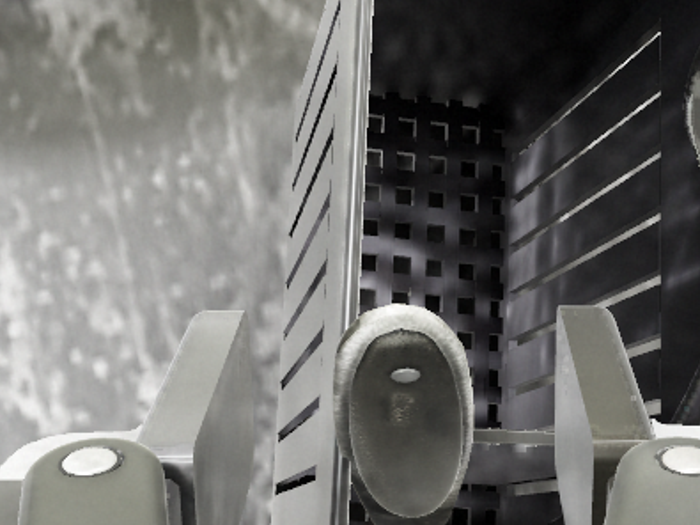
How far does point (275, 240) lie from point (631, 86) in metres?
0.096

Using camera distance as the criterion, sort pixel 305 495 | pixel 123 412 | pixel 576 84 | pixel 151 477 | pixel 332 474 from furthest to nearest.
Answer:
1. pixel 123 412
2. pixel 576 84
3. pixel 305 495
4. pixel 332 474
5. pixel 151 477

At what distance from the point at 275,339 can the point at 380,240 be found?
0.032m

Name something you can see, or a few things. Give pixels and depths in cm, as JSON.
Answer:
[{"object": "dark utensil", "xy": [422, 465], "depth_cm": 18.1}]

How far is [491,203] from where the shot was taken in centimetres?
30.7

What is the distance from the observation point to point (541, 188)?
0.928 feet

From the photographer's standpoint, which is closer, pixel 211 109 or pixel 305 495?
pixel 305 495

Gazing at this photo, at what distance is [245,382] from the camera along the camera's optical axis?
0.157 m

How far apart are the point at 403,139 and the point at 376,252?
28mm

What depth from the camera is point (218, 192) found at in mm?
301

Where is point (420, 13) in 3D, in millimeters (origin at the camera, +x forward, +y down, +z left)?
(264, -50, -14)

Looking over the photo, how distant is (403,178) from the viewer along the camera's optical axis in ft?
1.001

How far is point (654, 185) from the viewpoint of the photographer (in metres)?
0.225

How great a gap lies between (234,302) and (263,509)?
0.046m

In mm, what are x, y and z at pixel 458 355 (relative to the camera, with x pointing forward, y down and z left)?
(158, 11, -13)

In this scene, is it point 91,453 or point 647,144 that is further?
point 647,144

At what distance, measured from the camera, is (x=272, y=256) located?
0.986 feet

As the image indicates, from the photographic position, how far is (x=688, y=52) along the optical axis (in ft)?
0.713
